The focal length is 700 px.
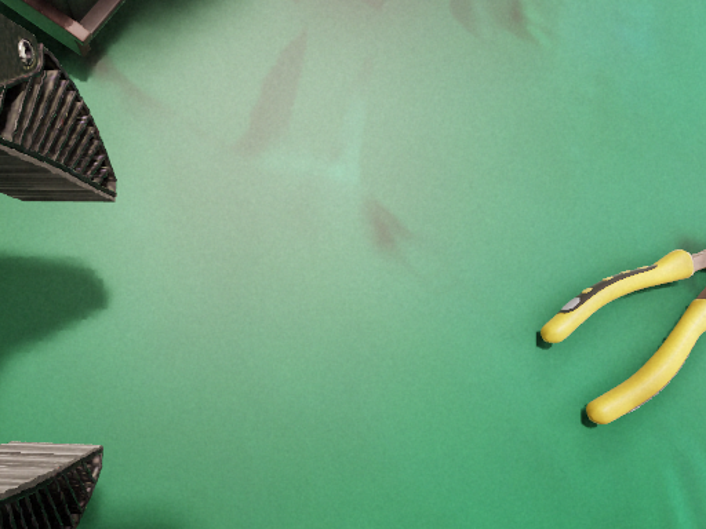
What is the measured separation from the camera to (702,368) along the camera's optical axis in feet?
1.07

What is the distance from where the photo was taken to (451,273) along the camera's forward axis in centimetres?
30.2

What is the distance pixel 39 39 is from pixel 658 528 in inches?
13.21

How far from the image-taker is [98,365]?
0.27m

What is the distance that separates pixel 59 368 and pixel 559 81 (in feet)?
0.81

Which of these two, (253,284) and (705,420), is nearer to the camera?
(253,284)

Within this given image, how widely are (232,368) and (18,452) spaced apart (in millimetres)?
114

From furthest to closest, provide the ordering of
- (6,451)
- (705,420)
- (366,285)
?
(705,420)
(366,285)
(6,451)

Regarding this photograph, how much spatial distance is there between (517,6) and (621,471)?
0.711ft

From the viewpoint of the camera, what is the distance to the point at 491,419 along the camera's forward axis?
30.1 cm

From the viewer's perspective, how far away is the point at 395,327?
0.965 feet

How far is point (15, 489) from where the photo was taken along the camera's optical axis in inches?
5.54

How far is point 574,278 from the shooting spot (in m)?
0.32

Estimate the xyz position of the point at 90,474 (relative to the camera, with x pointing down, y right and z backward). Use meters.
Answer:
(0.052, -0.065, -0.173)

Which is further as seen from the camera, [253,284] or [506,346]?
[506,346]

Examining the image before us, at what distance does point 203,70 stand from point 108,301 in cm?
10.0

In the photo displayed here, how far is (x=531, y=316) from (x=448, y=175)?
0.07 m

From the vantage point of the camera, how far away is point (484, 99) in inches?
12.25

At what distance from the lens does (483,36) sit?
1.028 feet

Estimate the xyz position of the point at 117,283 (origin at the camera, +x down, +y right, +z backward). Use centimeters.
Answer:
(0.7, -9.1, -27.1)

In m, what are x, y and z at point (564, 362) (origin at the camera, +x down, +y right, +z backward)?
(0.044, 0.095, -0.310)

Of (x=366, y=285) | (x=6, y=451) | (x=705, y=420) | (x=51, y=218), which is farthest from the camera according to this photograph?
(x=705, y=420)

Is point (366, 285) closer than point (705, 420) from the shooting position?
Yes
